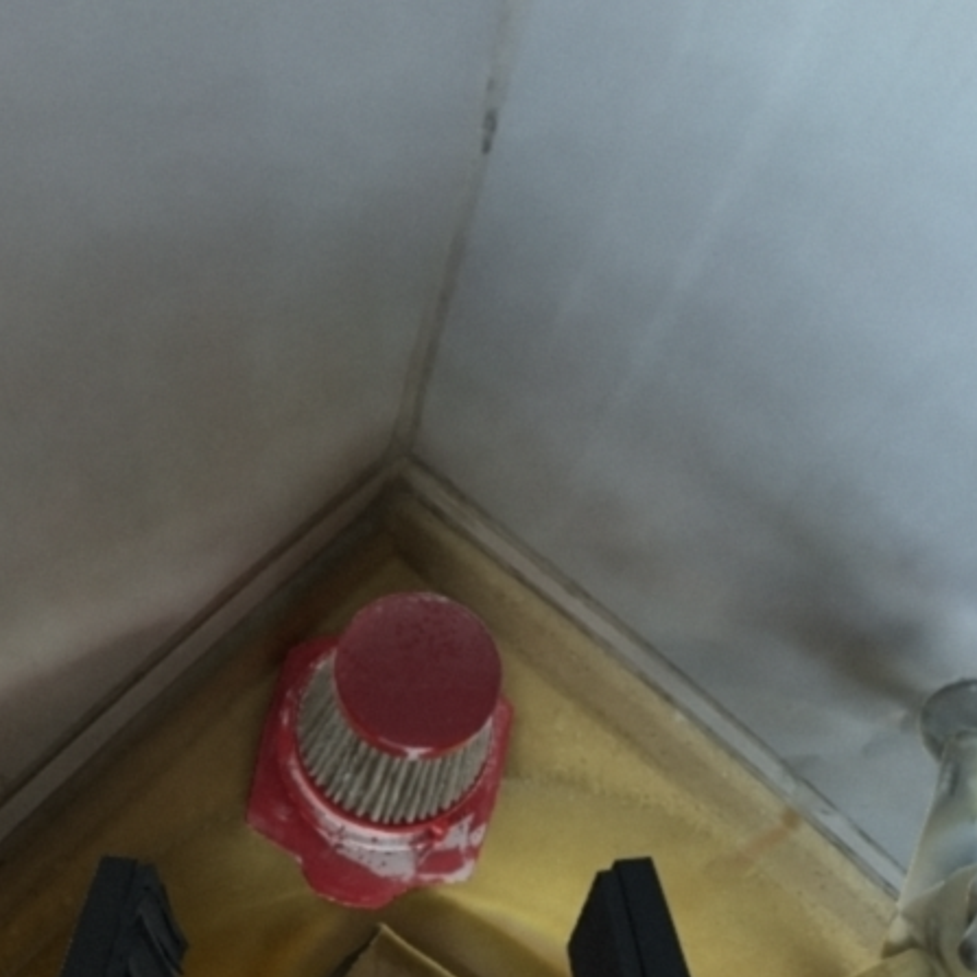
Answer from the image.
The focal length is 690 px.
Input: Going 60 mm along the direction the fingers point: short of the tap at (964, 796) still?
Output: No
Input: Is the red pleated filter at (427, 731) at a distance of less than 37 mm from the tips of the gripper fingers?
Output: No
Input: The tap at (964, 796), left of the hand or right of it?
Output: Right
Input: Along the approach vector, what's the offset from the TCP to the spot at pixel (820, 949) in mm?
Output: 60 mm
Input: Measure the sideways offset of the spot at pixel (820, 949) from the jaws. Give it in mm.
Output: 210 mm to the right
